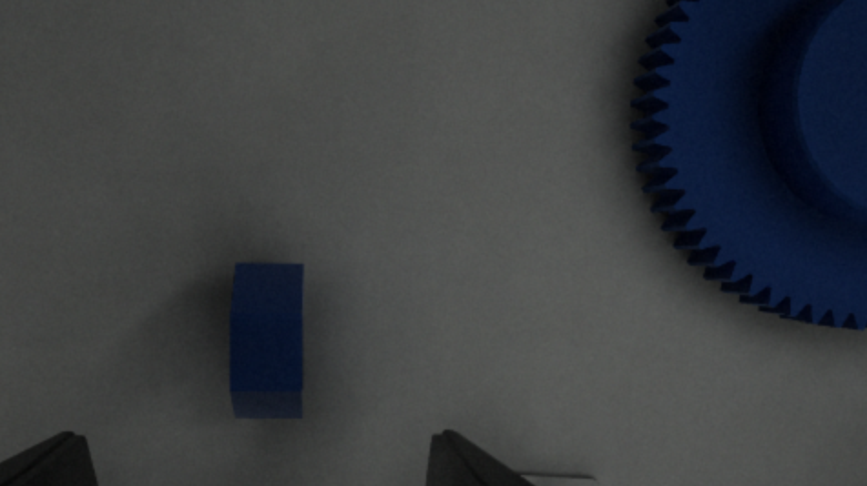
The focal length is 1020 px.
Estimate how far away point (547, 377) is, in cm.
15.2
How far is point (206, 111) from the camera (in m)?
0.151
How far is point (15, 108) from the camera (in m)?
0.150
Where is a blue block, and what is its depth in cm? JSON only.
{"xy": [277, 339], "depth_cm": 12.5}
